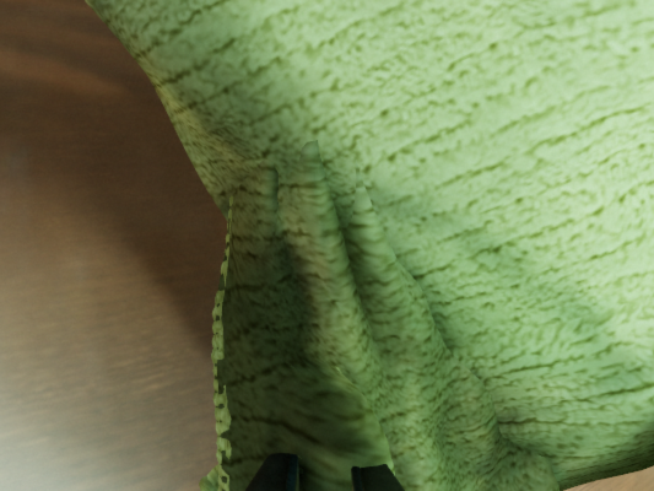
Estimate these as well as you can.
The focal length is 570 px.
| point (x=463, y=237) z-depth (cm) | 9.5 |
| est. distance point (x=221, y=410) to point (x=638, y=473) (cm) | 50.0 |
| point (x=638, y=473) depth value (cm) | 48.8 |
